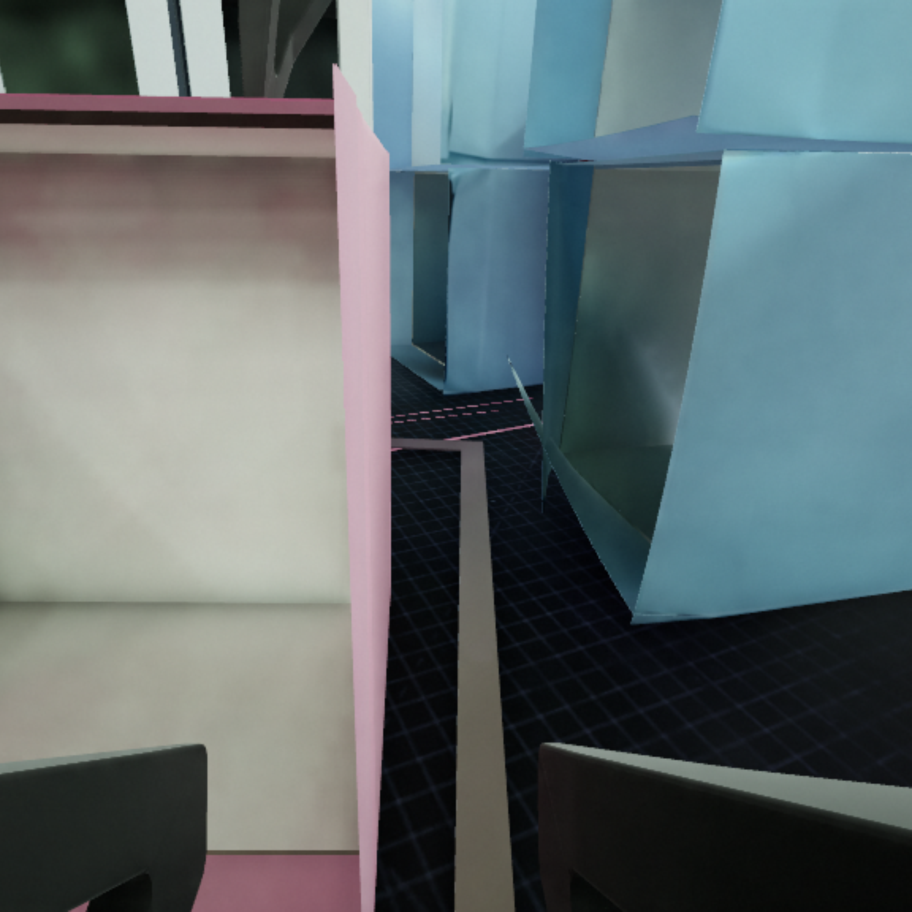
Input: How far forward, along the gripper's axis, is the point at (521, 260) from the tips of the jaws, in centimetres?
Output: 36.3 cm
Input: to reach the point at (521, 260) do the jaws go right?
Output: Yes
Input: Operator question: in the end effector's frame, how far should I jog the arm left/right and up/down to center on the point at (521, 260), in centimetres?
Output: Right 7.9 cm, up 18.6 cm
